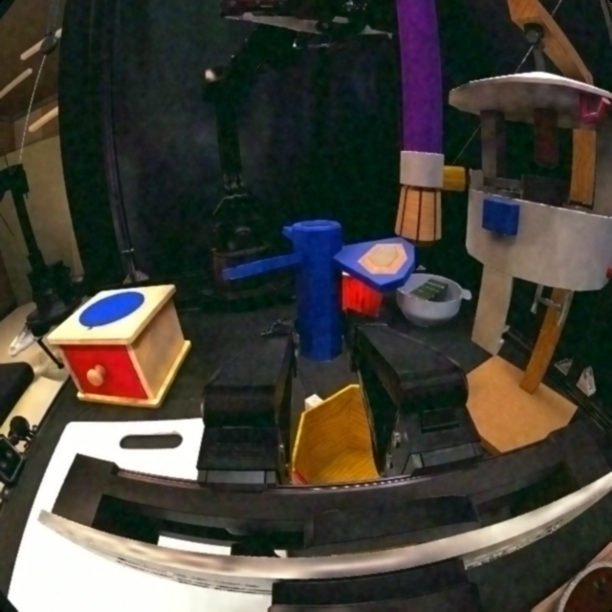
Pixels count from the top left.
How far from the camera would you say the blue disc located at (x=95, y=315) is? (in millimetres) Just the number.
327
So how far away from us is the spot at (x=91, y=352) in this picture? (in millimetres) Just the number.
300
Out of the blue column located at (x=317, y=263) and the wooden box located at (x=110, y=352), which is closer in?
blue column
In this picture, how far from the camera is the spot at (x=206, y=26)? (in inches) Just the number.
18.6
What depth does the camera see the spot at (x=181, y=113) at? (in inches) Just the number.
22.8
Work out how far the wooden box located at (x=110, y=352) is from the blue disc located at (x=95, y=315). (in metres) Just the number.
0.070
